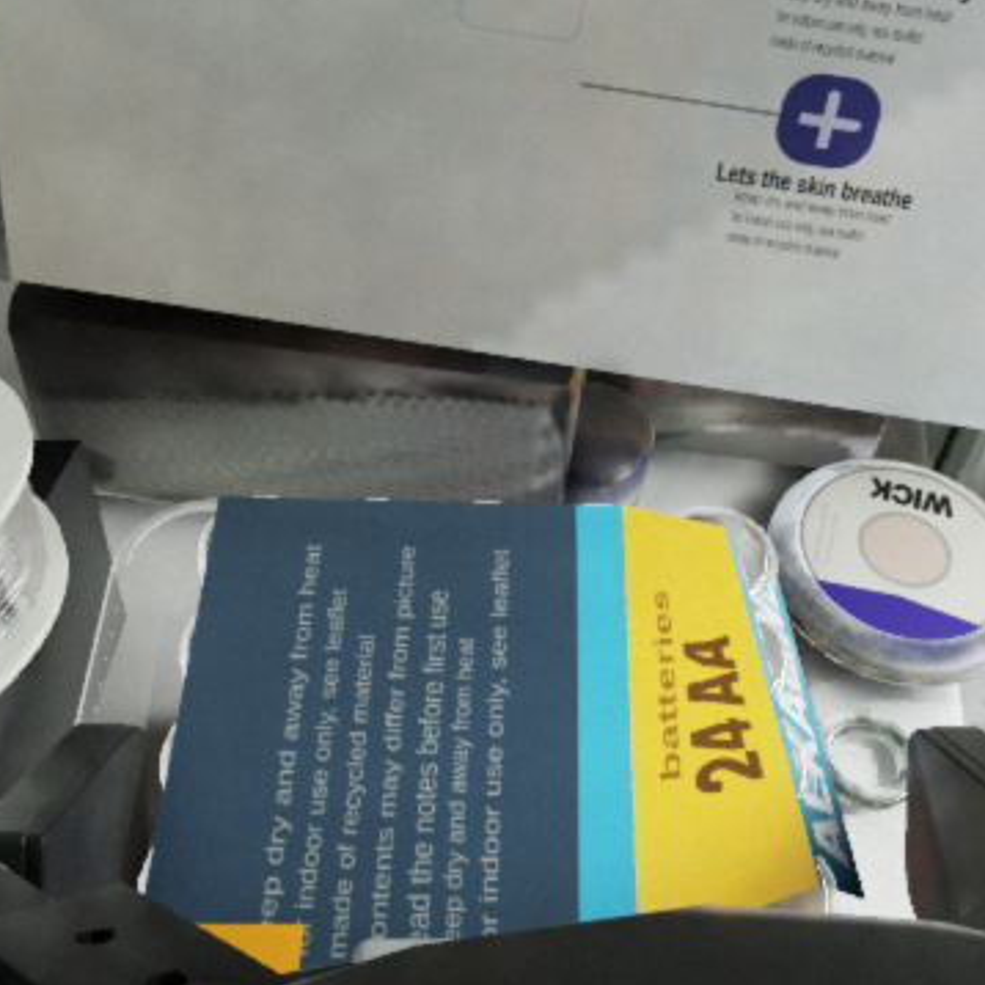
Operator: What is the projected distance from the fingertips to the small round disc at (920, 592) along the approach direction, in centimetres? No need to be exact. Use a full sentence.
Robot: For the fingertips to be even with the small round disc at (920, 592), the arm must advance 5 centimetres.
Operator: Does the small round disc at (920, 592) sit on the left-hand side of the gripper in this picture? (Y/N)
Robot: N
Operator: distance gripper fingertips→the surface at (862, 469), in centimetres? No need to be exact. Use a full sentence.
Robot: From the fingertips, the distance to the surface at (862, 469) comes to 9 centimetres.
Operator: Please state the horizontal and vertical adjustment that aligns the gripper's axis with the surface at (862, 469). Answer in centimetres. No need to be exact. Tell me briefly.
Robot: You'd move 6 centimetres to the right and 3 centimetres up.
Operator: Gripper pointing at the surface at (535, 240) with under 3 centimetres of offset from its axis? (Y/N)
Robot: N
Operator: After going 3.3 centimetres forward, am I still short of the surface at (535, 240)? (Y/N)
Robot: N
